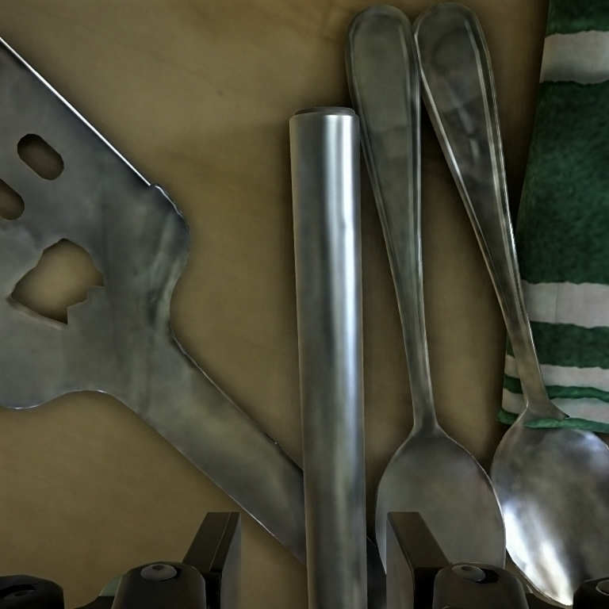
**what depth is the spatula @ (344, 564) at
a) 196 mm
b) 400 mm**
a

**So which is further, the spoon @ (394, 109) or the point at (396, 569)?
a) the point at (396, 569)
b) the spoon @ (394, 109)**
b

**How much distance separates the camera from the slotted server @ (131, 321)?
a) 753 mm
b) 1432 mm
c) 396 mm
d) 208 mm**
d

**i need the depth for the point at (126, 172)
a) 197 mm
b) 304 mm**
a

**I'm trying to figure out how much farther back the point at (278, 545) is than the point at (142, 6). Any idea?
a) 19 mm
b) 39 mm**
b

